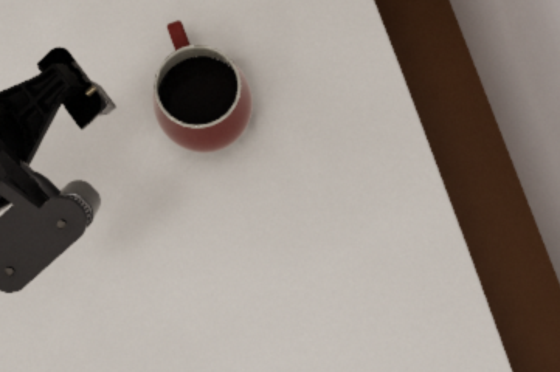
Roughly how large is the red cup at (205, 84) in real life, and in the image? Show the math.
Real size: about 9.7 cm
Edges: (189, 150), (214, 48)
Apparent size = sqrt((214 - 189)^2 + (150 - 48)^2) = 105 px
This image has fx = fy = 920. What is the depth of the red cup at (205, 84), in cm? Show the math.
Distance = focal length * real size / apparent size = 920 * 9.7 / 105 = 85.0 cm
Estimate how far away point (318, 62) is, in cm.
88.4
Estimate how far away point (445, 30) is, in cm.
165.9
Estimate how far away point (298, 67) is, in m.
0.88
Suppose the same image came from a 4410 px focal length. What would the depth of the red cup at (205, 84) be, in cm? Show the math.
Distance = focal length * real size / apparent size = 4410 * 9.7 / 105 = 407.4 cm
